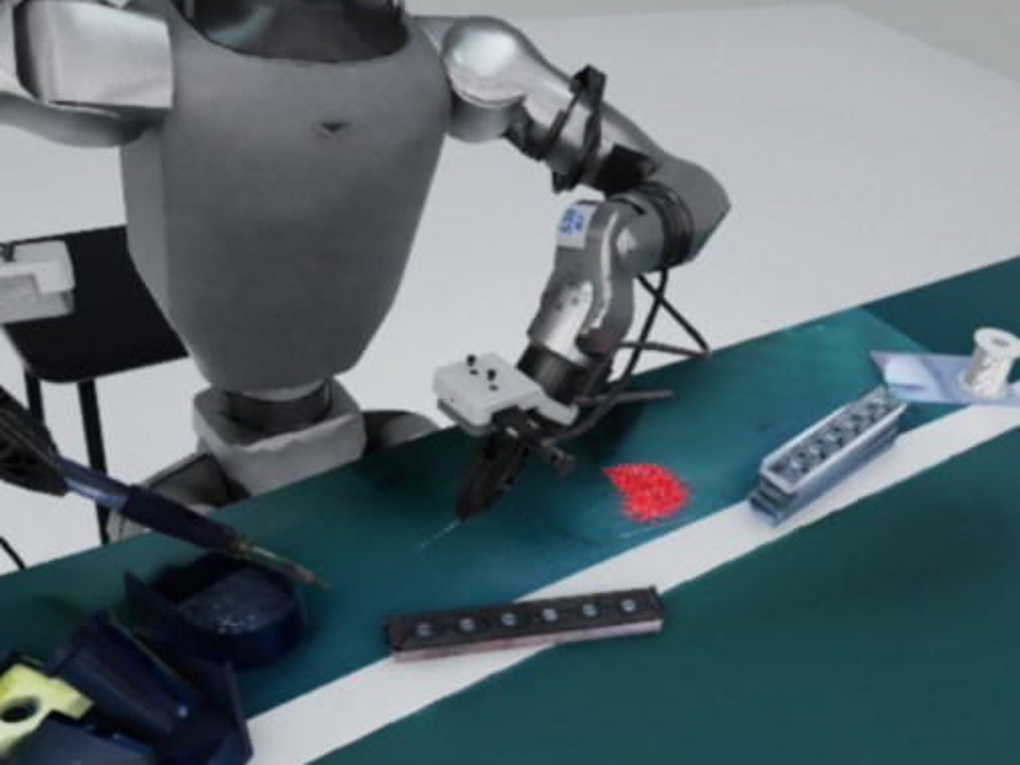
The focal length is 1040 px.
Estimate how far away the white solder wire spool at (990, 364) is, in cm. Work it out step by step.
Physical size ≈ 7.4 cm
Endpoints: (976, 396), (1005, 332)
Size in pixels = √((1005 - 976)² + (396 - 332)²) = 70 px
Distance from the camera = focal length × physical size / size in pixels = 1040 × 7.4 / 70 = 109.9 cm
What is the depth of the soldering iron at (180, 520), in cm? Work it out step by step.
Physical size ≈ 15.5 cm
Endpoints: (63, 474), (313, 574)
Size in pixels = √((313 - 63)² + (574 - 474)²) = 269 px
Distance from the camera = focal length × physical size / size in pixels = 1040 × 15.5 / 269 = 59.9 cm
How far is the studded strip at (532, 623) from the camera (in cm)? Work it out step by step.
Physical size ≈ 20.0 cm
Endpoints: (386, 640), (663, 608)
Size in pixels = √((663 - 386)² + (640 - 608)²) = 279 px
Distance from the camera = focal length × physical size / size in pixels = 1040 × 20.0 / 279 = 74.6 cm
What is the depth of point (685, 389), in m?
1.040
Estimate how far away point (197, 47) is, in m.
0.640
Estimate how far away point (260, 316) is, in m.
0.784
